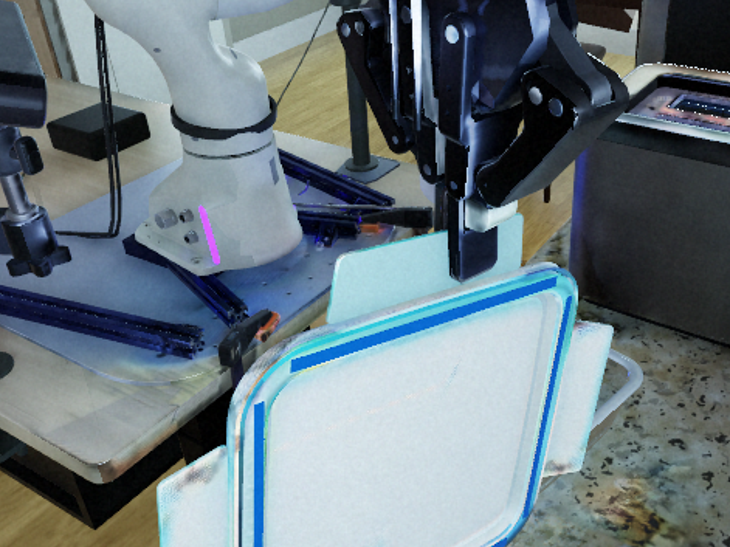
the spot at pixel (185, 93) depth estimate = 91.2 centimeters
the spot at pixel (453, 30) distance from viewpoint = 25.4 centimeters
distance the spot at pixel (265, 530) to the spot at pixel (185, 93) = 68.0 centimeters
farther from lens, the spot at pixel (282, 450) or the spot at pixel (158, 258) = the spot at pixel (158, 258)
